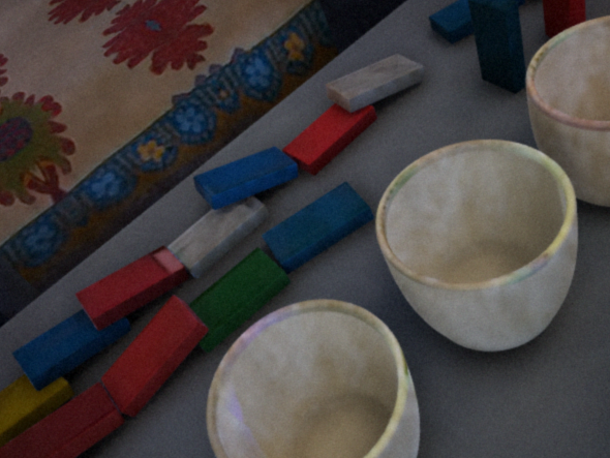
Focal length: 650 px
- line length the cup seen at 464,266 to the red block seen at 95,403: 148 millimeters
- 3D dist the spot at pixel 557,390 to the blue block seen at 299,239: 115 millimeters
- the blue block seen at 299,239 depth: 270 millimeters
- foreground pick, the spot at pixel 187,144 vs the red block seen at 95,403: the red block seen at 95,403
